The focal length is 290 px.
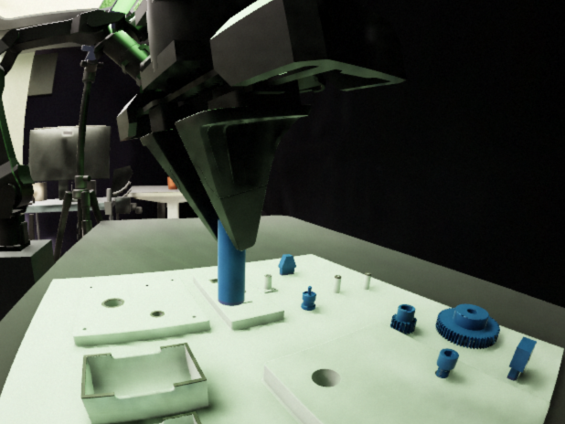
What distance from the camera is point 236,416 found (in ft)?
0.402

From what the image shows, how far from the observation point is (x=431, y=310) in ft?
0.839

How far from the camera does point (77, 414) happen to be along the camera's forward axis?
0.096 meters

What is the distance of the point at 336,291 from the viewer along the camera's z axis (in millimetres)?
303

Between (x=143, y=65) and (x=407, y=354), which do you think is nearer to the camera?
(x=407, y=354)

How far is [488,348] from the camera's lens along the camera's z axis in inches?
6.90

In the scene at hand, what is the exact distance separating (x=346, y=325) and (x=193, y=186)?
0.173 m

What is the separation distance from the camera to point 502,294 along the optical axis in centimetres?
29.7

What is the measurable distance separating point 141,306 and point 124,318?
0.083ft

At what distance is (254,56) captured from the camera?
0.068 meters

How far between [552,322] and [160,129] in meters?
0.417

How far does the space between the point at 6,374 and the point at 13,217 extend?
41.0 cm

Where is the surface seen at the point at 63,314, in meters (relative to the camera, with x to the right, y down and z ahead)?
(-0.194, 0.092, 0.192)

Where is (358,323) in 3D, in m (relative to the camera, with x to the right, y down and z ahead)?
(0.068, 0.097, 0.234)

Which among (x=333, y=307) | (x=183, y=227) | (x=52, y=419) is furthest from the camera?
(x=183, y=227)

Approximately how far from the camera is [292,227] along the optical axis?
2.423 ft

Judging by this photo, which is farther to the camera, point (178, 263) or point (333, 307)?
point (178, 263)
